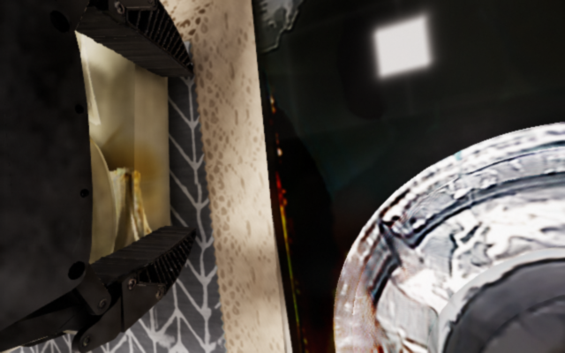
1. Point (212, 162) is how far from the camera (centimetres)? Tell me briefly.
Point (212, 162) has a depth from the camera of 16.8 centimetres.
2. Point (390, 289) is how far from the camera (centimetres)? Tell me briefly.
Point (390, 289) has a depth from the camera of 13.3 centimetres.
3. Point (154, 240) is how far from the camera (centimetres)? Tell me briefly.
Point (154, 240) has a depth from the camera of 14.7 centimetres.
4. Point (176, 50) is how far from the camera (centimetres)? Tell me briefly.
Point (176, 50) has a depth from the camera of 14.0 centimetres.
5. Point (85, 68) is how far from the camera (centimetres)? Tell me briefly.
Point (85, 68) has a depth from the camera of 16.0 centimetres.
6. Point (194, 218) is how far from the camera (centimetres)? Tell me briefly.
Point (194, 218) has a depth from the camera of 17.7 centimetres.
